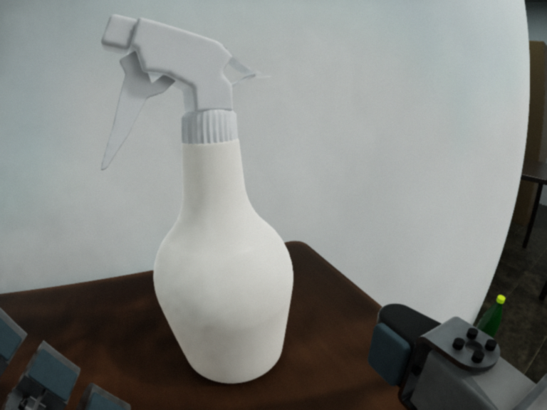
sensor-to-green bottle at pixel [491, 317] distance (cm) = 85
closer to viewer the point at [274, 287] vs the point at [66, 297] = point at [274, 287]
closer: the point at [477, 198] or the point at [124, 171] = point at [124, 171]
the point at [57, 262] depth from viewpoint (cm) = 26
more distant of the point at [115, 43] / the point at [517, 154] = point at [517, 154]
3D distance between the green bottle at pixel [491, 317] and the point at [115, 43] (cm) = 133
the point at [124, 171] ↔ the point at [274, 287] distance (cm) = 21
